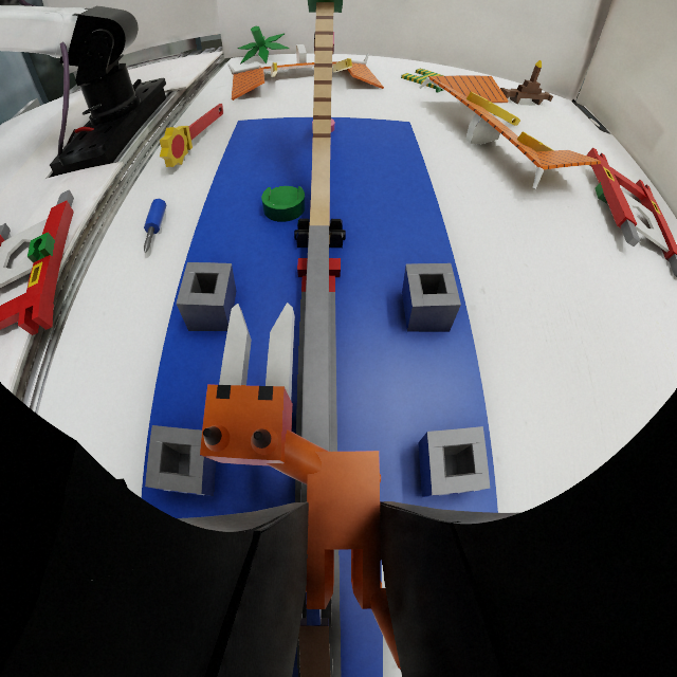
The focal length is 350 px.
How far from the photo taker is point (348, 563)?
0.140m

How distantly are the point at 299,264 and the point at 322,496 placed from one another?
5.87 inches

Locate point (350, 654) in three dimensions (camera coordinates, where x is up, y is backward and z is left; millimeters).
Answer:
(-149, -117, -6)

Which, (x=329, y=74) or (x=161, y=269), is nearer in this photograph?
(x=329, y=74)

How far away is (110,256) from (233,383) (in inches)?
8.59

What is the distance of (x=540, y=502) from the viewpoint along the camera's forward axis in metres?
0.163

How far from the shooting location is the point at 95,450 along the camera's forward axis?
0.549ft

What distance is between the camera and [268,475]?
0.519 ft

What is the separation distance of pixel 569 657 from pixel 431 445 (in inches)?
5.26

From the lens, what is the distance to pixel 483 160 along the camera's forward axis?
31.3cm

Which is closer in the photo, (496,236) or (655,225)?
(496,236)

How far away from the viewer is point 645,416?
0.187 m

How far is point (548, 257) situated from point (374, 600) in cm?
27.9

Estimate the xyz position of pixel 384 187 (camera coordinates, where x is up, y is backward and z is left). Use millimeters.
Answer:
(120, -259, -37)

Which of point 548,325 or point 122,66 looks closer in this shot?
point 548,325

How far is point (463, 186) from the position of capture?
286mm

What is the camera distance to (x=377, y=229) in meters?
0.236
